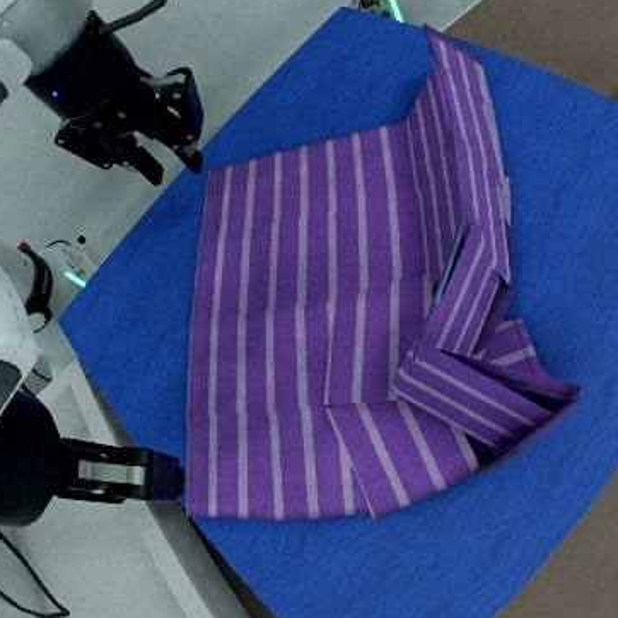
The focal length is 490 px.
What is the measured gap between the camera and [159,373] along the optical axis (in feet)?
1.374

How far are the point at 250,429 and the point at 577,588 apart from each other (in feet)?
1.022

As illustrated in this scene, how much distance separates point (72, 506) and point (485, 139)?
588 mm

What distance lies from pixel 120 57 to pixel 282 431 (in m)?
0.296

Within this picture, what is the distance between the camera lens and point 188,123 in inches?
13.82

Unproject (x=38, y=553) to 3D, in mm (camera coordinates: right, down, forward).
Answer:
(-332, 321, 506)

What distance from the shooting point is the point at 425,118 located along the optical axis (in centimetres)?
36.9

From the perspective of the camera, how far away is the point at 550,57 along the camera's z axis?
1.661ft

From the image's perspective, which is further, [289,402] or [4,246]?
[4,246]

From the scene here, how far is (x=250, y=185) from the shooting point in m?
0.452

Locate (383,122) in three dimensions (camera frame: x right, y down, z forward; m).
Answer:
(0.071, -0.172, 0.430)

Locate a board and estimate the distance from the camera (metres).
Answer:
[596,268], 0.319 metres

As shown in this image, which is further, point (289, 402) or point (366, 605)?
point (289, 402)

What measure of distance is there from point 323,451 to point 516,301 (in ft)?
0.571

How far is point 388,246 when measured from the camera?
14.90 inches

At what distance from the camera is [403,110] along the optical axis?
42.7 centimetres

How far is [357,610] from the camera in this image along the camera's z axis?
0.296 meters

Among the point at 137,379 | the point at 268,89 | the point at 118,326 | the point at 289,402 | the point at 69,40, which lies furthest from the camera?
the point at 268,89
